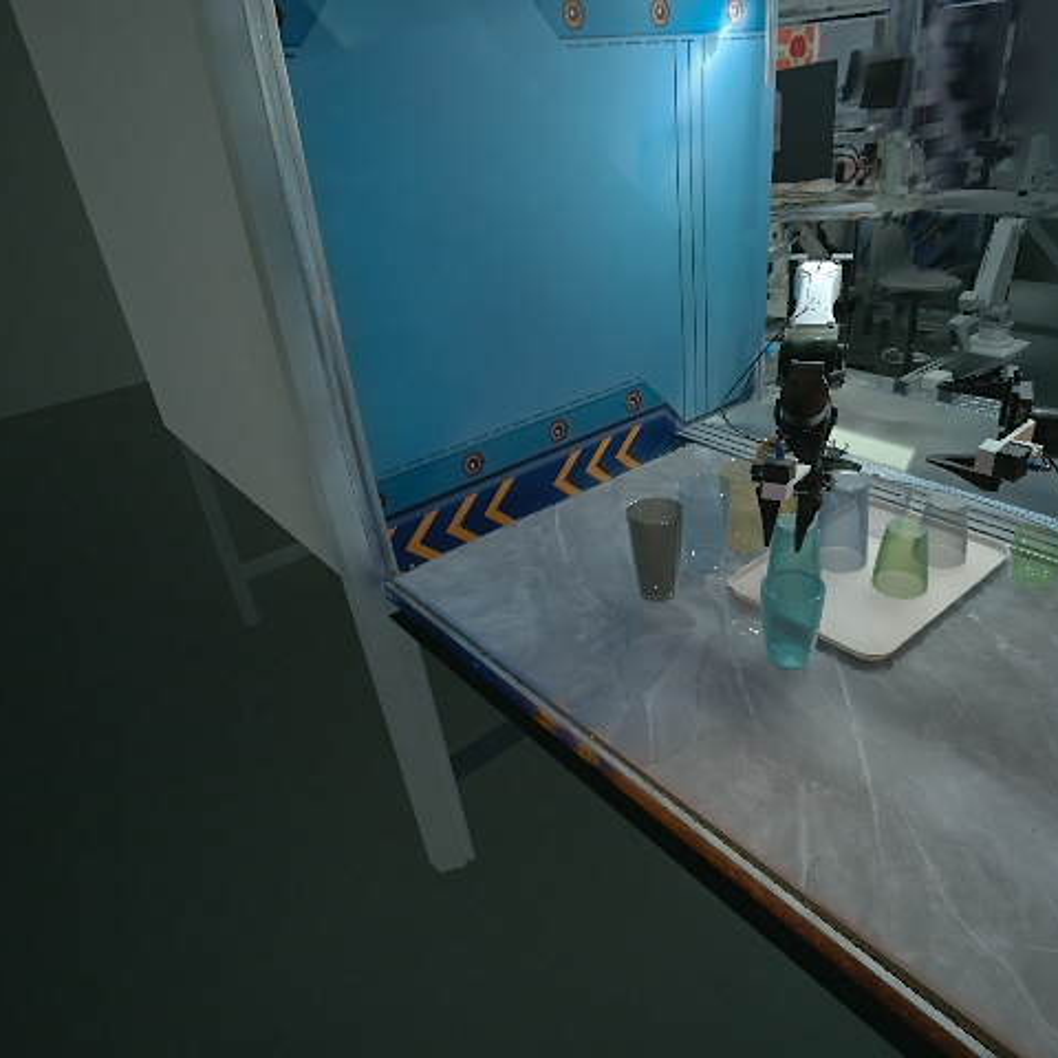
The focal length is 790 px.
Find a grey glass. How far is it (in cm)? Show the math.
Position in the image: (655, 565)
Edges: (655, 496), (655, 601)
Size in pixels = 601 - 496 = 105 px
Physical size ~ 15.5 cm
Distance = focal length * physical size / size in pixels = 790 * 15.5 / 105 = 116.6 cm
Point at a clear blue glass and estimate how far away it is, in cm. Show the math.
Position in the image: (702, 521)
Edges: (705, 474), (705, 572)
Size in pixels = 572 - 474 = 98 px
Physical size ~ 15.2 cm
Distance = focal length * physical size / size in pixels = 790 * 15.2 / 98 = 122.5 cm
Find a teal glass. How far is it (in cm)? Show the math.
Position in the image: (796, 624)
Edges: (793, 568), (793, 669)
Size in pixels = 669 - 568 = 101 px
Physical size ~ 12.9 cm
Distance = focal length * physical size / size in pixels = 790 * 12.9 / 101 = 100.9 cm
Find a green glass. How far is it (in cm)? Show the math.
Position in the image: (1039, 571)
Edges: (1040, 592), (1045, 522)
Size in pixels = sqrt((1045 - 1040)**2 + (592 - 522)**2) = 70 px
Physical size ~ 10.3 cm
Distance = focal length * physical size / size in pixels = 790 * 10.3 / 70 = 116.2 cm
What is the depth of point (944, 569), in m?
1.18
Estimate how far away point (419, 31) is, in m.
1.09
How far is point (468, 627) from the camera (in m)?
1.16
